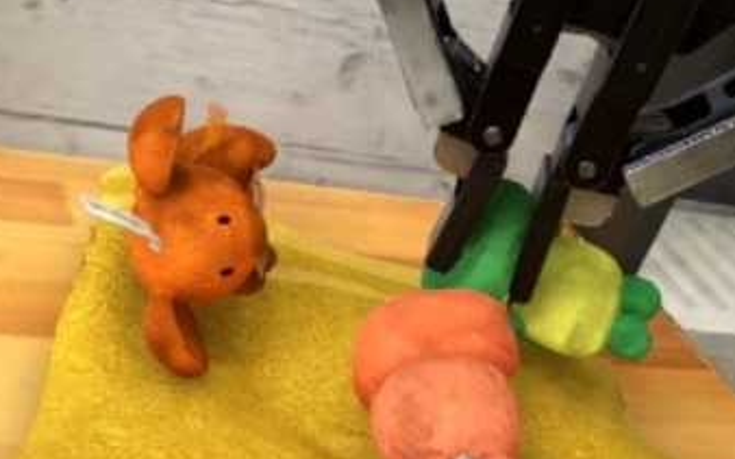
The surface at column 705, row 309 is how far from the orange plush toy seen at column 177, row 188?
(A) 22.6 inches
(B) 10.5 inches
B
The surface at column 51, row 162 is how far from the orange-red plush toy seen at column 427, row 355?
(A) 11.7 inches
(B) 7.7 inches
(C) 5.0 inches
B
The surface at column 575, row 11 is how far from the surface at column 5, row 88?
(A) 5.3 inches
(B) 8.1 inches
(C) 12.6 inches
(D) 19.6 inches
B
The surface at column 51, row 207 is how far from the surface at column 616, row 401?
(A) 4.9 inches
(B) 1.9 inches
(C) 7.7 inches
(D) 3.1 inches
C
